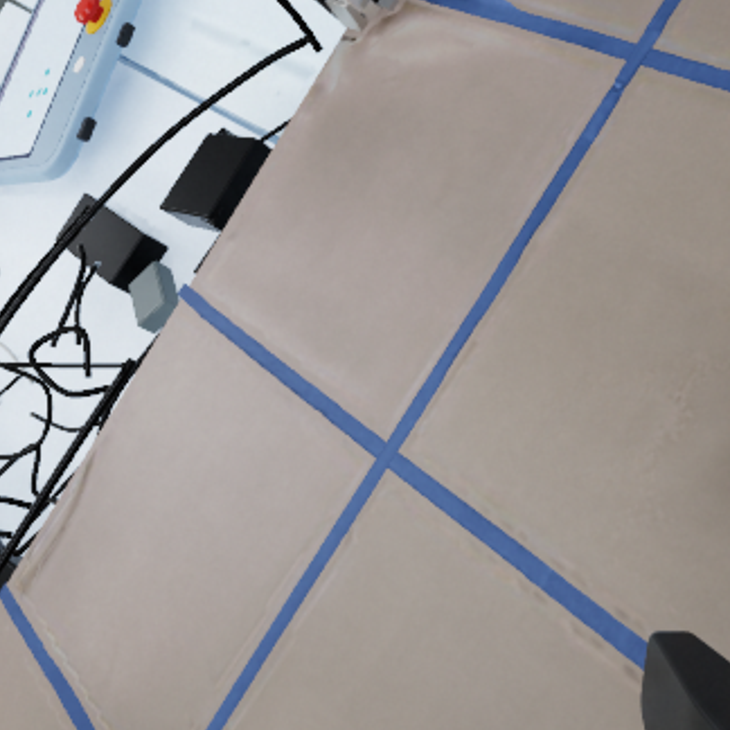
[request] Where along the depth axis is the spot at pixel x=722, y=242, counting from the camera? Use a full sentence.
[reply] The camera is separated from the spot at pixel x=722, y=242 by 511 mm.
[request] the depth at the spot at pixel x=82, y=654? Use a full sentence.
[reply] The spot at pixel x=82, y=654 appears at a camera distance of 697 mm.
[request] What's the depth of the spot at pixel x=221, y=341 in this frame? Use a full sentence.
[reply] The estimated depth of the spot at pixel x=221, y=341 from the camera is 718 mm.
